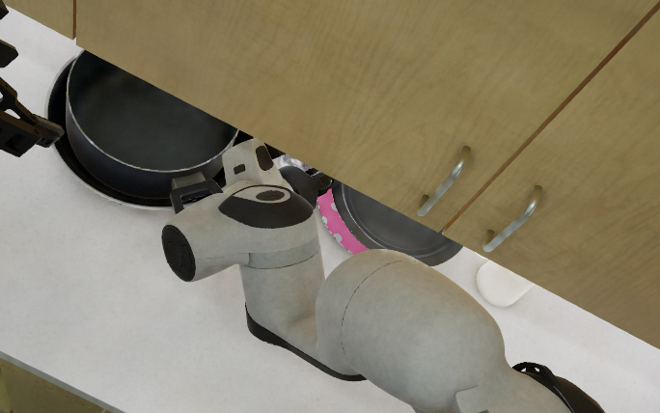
In the real scene, the point at (41,287) and the point at (72,213) are separated by 11.6 cm, point to point.
The distance between the lens and the point at (100,242) is 110.9 cm.
The 3D distance between the point at (100,242) and the point at (67,326) comes to 12.8 cm.
The range from the camera to the point at (23,320) is 103.2 cm.
Relative to the camera, the point at (72,213) sits at a depth of 111.7 cm.
Checking the point at (29,337) against the point at (60,393), the one with less depth is the point at (29,337).
The distance between the camera and the point at (67,326) comes out to 104.4 cm.
The z-distance from the camera to the point at (41,287) is 105.8 cm.
